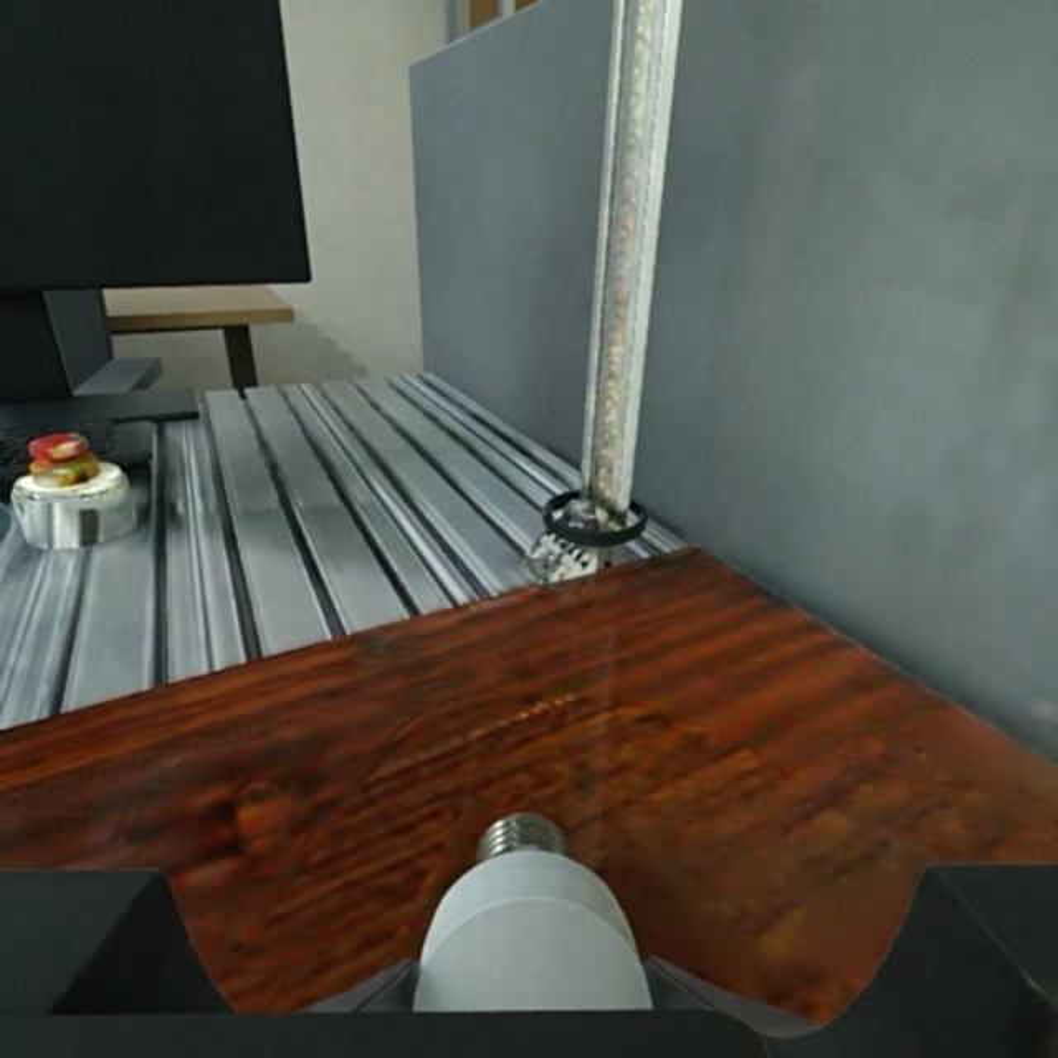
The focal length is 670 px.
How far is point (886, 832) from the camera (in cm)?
22.9
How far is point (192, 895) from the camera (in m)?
0.203
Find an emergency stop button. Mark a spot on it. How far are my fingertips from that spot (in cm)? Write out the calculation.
Where the fingertips would meet: at (526, 976), depth ~ 14.0 cm
Emergency stop button: at (60, 505), depth ~ 38.5 cm
Forward = object depth - fingertip depth = 38.5 - 14.0 = 24.5 cm
Right of the fingertips ~ -27.1 cm
Down from the fingertips ~ -10.8 cm
Straight-line distance = sqrt(forward**2 + right**2 + down**2) = sqrt(24.5**2 + (-27.1)**2 + (-10.8)**2) = 38.1 cm
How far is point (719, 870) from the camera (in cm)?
21.5
